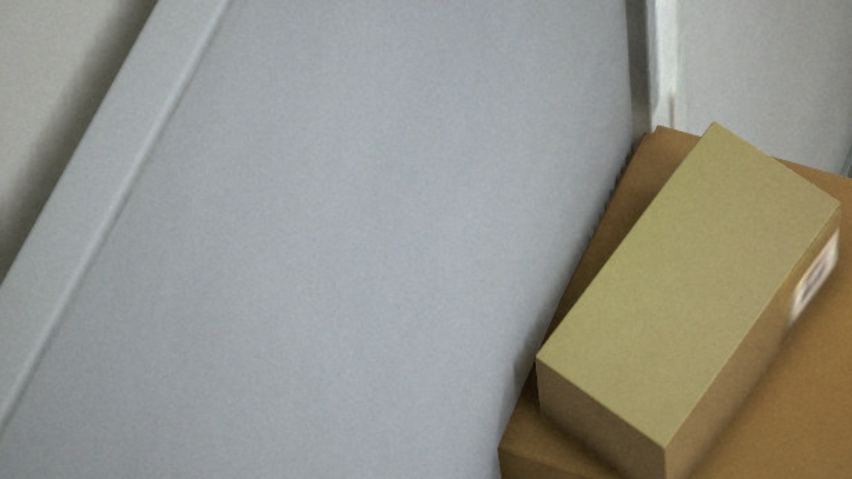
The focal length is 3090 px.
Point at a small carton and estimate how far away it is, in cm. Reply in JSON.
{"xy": [731, 216], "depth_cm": 138.0}
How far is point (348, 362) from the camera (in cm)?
112.9
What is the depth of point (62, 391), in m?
0.872
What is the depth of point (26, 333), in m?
0.850
